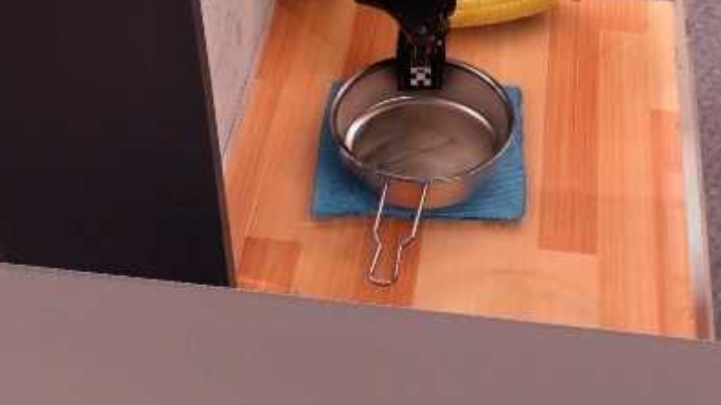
<question>Tell me if pixel column 143, row 402 is farther away than pixel column 517, row 176. Return JSON.</question>
<answer>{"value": false}</answer>
<question>Tell me if the silver metal pot near column 444, row 132 is farther away than pixel column 154, row 376. Return JSON.</question>
<answer>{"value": true}</answer>
<question>How long would a straight line from pixel column 568, row 216 to the silver metal pot near column 444, row 132 be? In mm, please. Return JSON.</question>
<answer>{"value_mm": 85}</answer>
<question>Checking: how far is pixel column 154, row 376 from pixel column 143, row 402? In mm, please. Return JSON.</question>
<answer>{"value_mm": 7}</answer>
<question>What's the z-distance of pixel column 449, row 289 from the camera? In mm, please. Return JSON.</question>
<answer>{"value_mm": 554}</answer>
